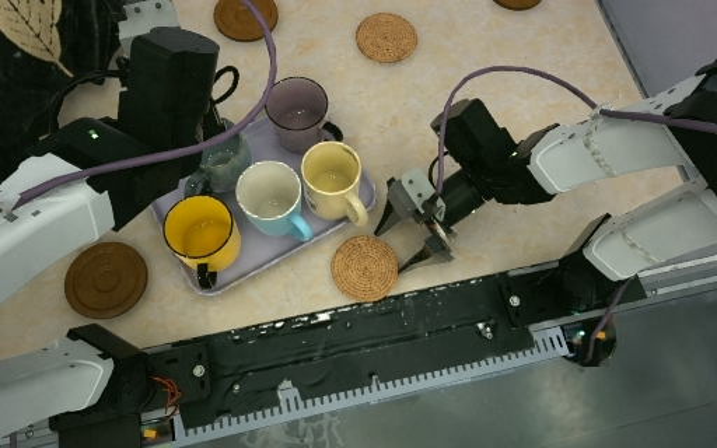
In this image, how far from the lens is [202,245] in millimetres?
722

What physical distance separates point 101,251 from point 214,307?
7.13 inches

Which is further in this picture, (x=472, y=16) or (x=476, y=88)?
(x=472, y=16)

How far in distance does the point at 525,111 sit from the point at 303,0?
17.28 inches

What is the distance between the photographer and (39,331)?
68.0 cm

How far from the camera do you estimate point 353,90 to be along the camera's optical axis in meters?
0.840

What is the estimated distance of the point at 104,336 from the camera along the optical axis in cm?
54.2

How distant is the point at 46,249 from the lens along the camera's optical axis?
0.351 metres

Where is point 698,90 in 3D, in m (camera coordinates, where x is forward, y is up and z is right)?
(0.385, 0.102, 0.260)

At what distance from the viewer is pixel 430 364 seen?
0.684 m

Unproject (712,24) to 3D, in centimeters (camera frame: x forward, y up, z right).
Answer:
(78.3, 31.1, 55.0)

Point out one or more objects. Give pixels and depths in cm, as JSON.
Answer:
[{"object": "light blue cup", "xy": [265, 188], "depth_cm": 72.2}, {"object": "light brown coaster", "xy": [370, 279], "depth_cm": 71.9}, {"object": "cream yellow cup", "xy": [325, 161], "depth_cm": 73.3}]

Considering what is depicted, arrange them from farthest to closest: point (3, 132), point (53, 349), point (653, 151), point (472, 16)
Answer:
point (472, 16) → point (3, 132) → point (53, 349) → point (653, 151)

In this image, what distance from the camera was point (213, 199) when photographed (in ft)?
2.192

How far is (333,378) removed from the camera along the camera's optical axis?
0.672 meters

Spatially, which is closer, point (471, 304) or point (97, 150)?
point (97, 150)

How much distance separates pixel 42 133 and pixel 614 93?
2.964ft

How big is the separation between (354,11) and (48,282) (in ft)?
2.159
